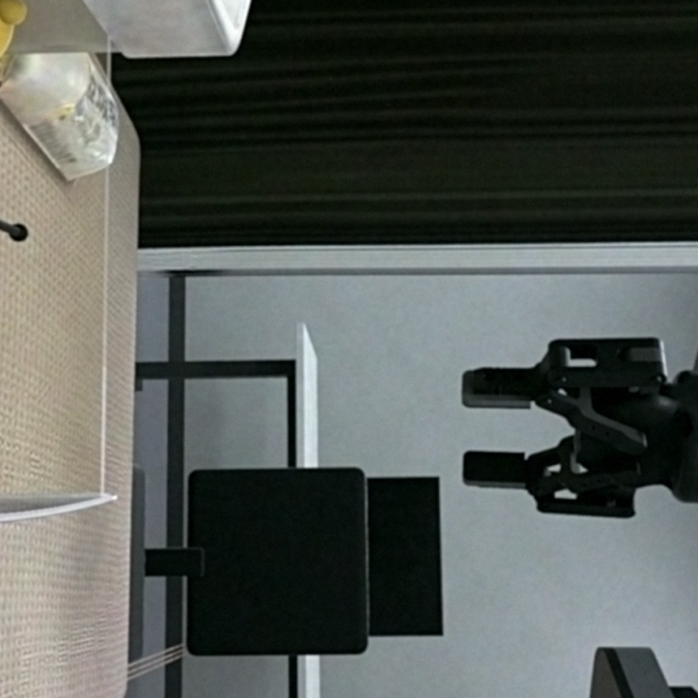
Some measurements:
> How much distance separates the camera from the spot at (555, 164)?
113.0 cm
> How far does the spot at (144, 140) lie from the point of view of this shot?
111.5 cm
> Checking: how far is the spot at (484, 224) from my camera right now?
119.3 cm
> the camera and the spot at (243, 77) less than 70 cm apart? Yes or no?
no
> How far does the spot at (587, 28) lie from the point of view of this shot?
104.9 cm
> At what distance from the camera does the spot at (417, 57) appear?
106.6 cm
